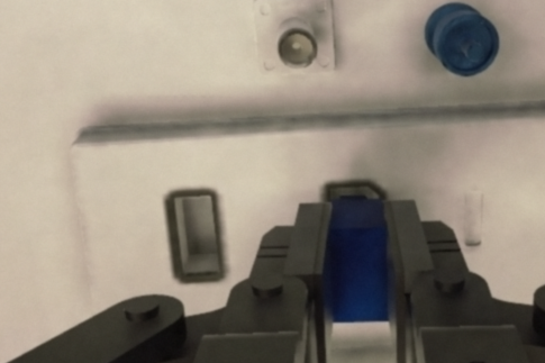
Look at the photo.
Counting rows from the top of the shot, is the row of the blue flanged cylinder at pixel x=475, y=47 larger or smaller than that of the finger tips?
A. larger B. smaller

B.

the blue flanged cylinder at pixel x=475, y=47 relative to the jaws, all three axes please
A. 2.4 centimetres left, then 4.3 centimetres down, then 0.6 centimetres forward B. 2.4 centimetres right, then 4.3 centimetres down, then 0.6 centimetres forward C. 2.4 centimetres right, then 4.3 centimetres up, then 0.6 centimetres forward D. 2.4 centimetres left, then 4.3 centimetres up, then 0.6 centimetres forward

C.

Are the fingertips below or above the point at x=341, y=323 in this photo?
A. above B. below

A.

